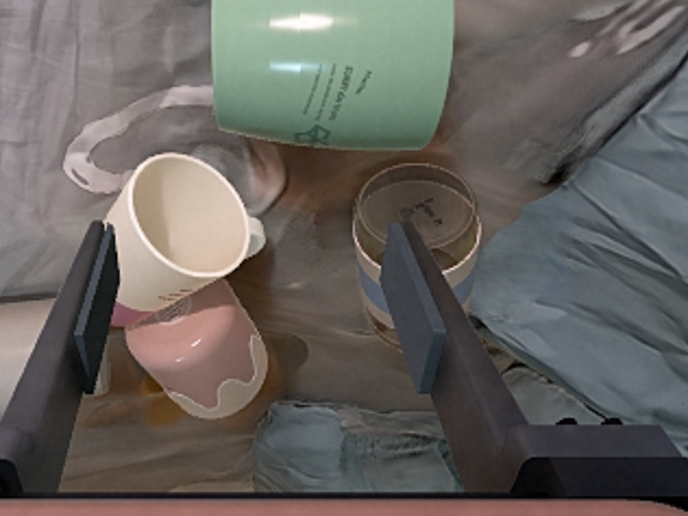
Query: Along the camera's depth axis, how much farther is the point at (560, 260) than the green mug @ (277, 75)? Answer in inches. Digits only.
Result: 10.2
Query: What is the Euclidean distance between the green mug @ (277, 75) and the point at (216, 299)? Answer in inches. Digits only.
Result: 8.5
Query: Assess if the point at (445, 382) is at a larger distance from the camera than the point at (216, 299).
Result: No.
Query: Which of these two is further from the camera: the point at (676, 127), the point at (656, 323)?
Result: point at (656, 323)
